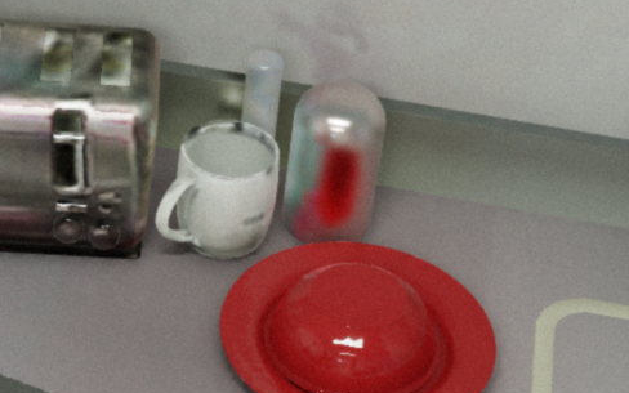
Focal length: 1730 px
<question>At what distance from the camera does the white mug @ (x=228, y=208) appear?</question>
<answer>Approximately 1.65 m</answer>
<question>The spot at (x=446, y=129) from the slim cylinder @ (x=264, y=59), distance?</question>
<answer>Approximately 0.21 m</answer>
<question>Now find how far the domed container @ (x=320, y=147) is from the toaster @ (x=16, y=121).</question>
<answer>Approximately 0.29 m</answer>
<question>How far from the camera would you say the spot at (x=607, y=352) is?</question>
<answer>Approximately 1.66 m</answer>
